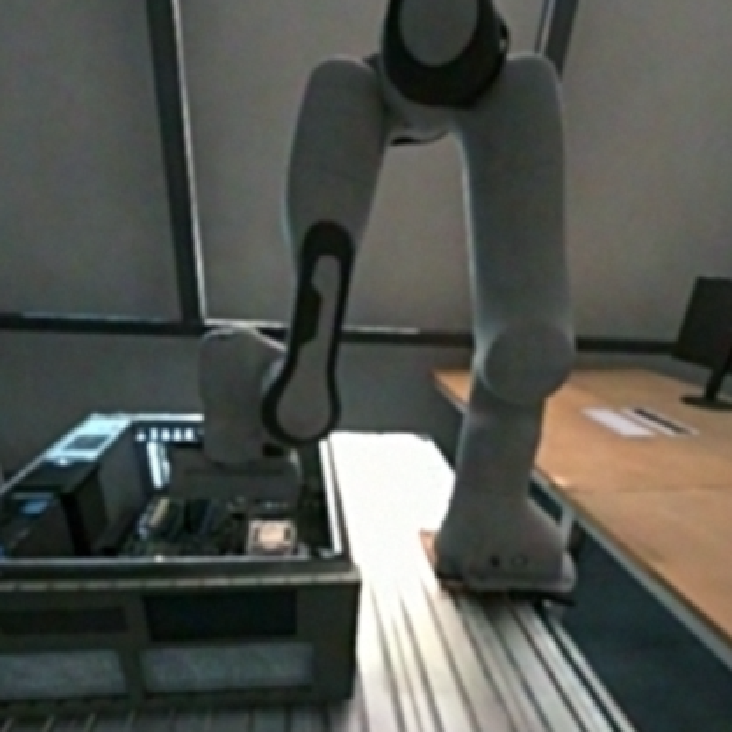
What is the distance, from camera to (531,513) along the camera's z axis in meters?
0.621

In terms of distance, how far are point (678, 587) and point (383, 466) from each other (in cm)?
62.2

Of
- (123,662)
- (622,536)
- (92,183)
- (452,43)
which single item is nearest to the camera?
(123,662)

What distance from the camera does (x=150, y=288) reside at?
84.71 inches

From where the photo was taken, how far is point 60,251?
2063 mm

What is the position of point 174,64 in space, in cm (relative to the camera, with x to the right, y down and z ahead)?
(-71.7, -103.4, 194.8)

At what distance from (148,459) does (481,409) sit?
0.587 m

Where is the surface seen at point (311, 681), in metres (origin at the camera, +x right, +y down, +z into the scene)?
(-0.058, 0.342, 0.394)

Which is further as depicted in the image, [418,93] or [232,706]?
[418,93]

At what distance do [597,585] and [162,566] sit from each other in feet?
6.710

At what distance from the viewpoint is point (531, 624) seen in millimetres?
546

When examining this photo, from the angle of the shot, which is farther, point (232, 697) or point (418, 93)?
point (418, 93)

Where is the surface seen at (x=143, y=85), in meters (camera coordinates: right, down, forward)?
(-0.873, -1.004, 2.012)

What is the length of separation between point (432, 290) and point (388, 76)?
1.877 m

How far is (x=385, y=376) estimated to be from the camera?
7.971 feet

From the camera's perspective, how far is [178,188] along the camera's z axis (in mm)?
2024

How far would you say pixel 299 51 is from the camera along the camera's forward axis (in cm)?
208.3

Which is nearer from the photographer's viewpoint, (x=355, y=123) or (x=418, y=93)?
(x=418, y=93)

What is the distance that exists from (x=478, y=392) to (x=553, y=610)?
924 millimetres

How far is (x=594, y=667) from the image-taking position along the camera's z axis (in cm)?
134.8

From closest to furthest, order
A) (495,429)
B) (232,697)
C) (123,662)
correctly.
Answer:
(123,662)
(232,697)
(495,429)

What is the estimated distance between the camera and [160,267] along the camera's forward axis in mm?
2143

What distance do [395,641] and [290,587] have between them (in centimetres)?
22.9
